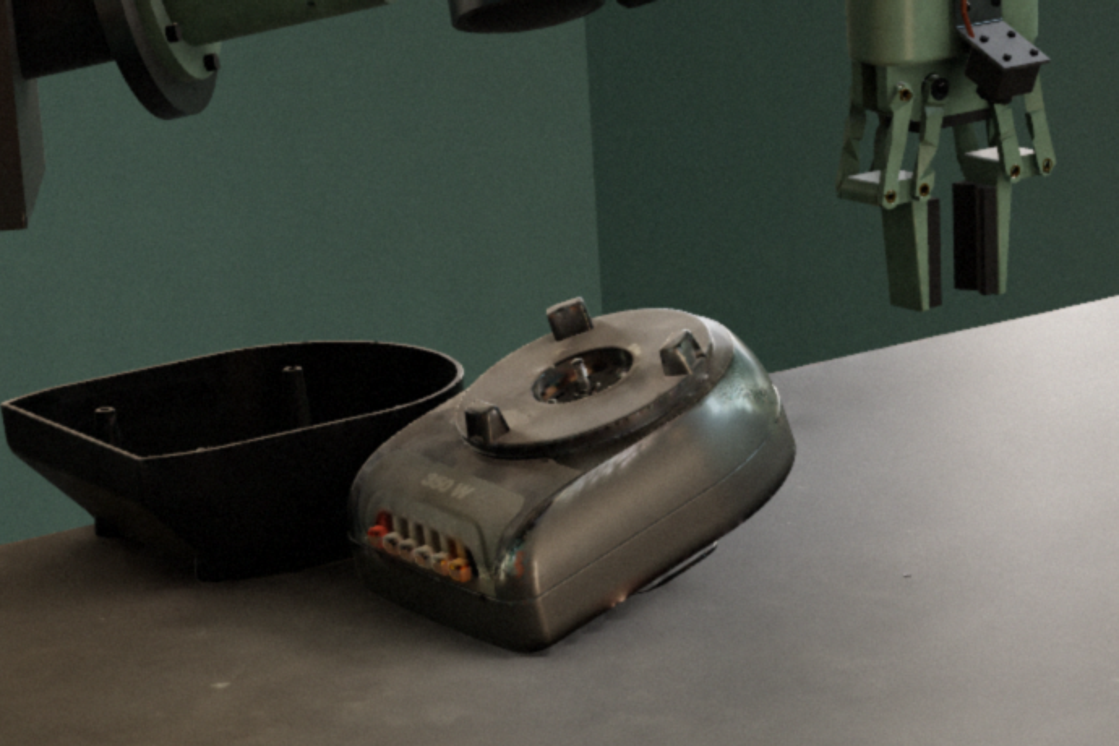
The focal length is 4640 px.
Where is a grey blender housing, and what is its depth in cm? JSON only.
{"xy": [578, 437], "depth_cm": 186.1}
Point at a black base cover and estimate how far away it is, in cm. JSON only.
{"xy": [250, 424], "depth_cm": 210.0}
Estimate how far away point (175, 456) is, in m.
1.923
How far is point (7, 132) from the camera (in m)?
2.526
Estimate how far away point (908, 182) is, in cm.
206.5
